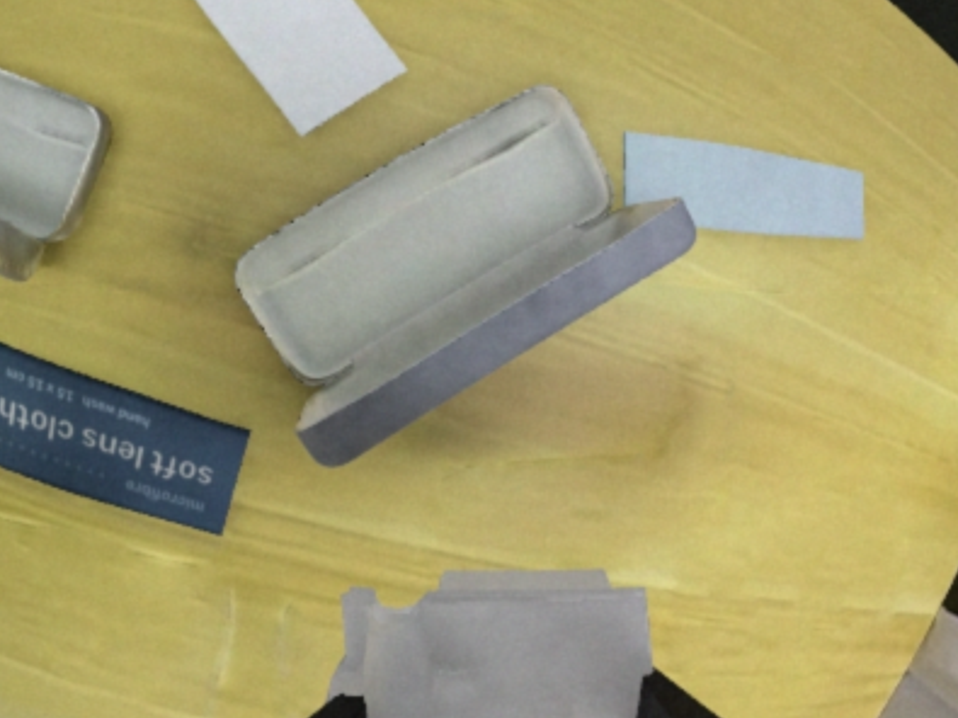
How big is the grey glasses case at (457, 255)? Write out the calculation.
Actual span: about 16.1 cm
Endpoints: (285, 363), (603, 165)
Span in pixels = sqrt((603 - 285)^2 + (363 - 165)^2) = 375 px
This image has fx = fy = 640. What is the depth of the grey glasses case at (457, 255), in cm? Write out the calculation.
Distance = focal length * actual span / span in pixels = 640 * 16.1 / 375 = 27.5 cm
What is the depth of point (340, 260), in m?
0.256
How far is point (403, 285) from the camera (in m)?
0.266
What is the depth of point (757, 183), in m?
0.297
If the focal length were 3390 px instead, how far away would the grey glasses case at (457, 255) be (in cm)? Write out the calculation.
Distance = focal length * actual span / span in pixels = 3390 * 16.1 / 375 = 145.5 cm
